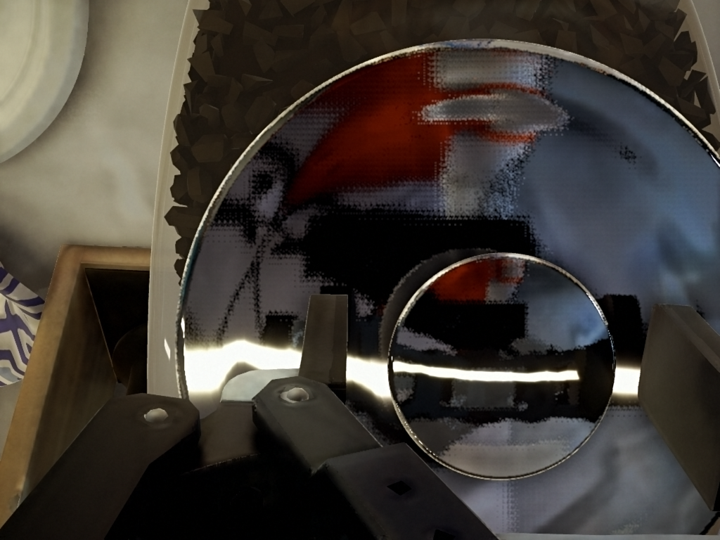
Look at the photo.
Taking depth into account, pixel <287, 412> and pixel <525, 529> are 86 millimetres apart.
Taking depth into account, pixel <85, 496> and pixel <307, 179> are 91 millimetres apart.
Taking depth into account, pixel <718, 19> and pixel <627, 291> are 172 millimetres apart.
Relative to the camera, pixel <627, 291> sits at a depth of 174 millimetres.
